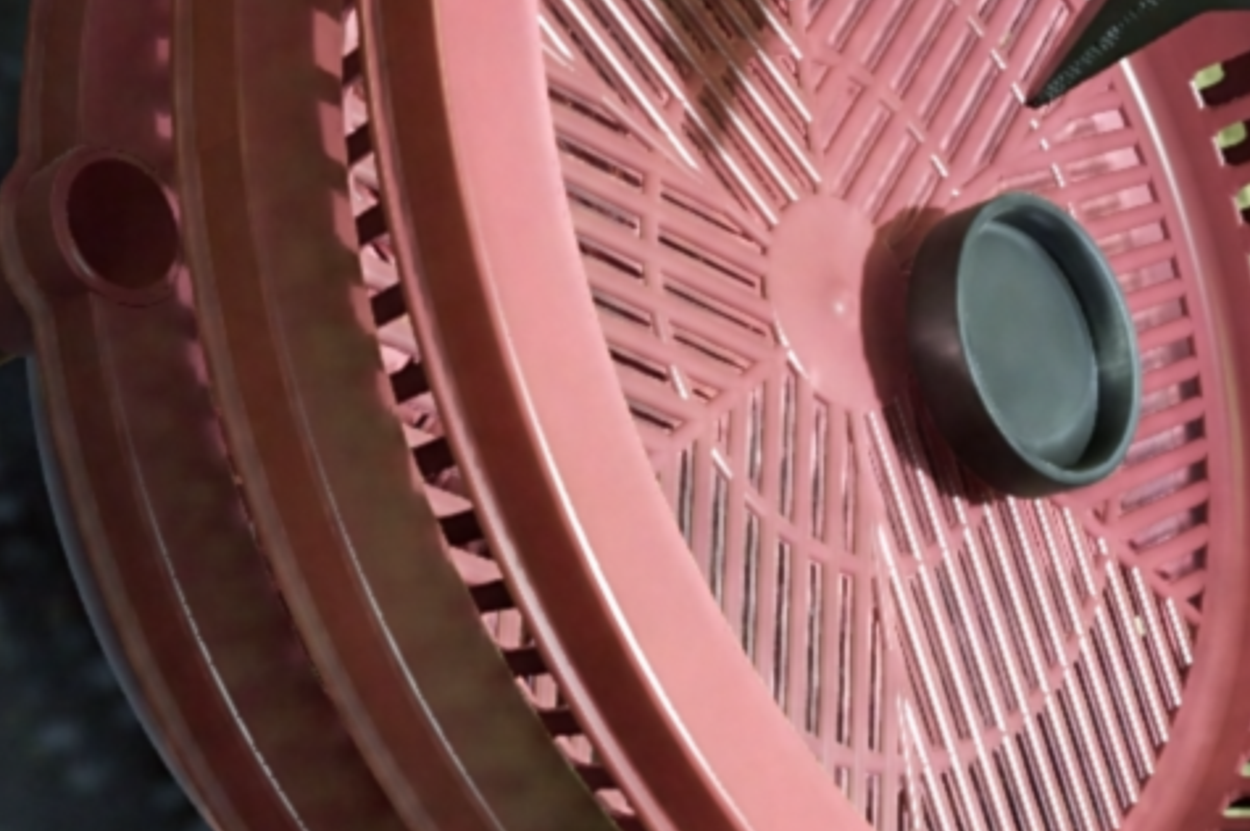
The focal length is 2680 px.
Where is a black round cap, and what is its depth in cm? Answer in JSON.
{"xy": [993, 348], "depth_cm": 49.0}
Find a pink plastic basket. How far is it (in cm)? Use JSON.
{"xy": [751, 769], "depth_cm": 35.0}
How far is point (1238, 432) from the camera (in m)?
0.56
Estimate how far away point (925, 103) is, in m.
0.51
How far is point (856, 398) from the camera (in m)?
0.48
